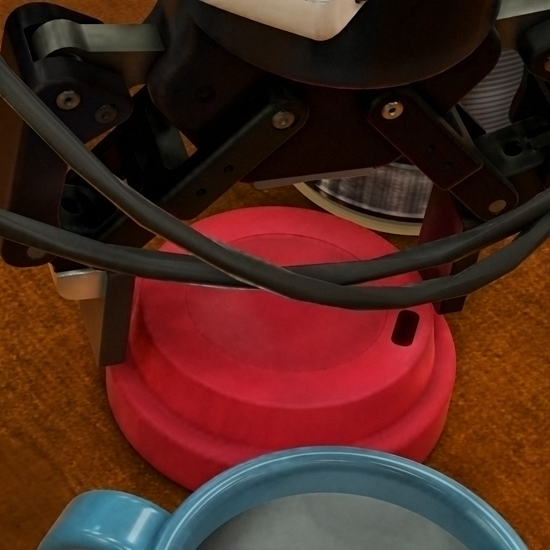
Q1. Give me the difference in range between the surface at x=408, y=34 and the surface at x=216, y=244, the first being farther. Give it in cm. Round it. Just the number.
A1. 7

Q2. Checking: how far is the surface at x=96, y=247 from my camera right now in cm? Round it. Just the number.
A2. 32

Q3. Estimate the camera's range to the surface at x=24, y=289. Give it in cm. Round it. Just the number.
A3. 53

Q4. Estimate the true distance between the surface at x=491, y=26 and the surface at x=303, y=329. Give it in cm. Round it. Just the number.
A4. 12

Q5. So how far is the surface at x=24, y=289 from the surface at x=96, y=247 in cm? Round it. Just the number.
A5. 22

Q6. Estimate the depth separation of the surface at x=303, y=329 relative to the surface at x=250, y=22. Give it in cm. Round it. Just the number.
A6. 11

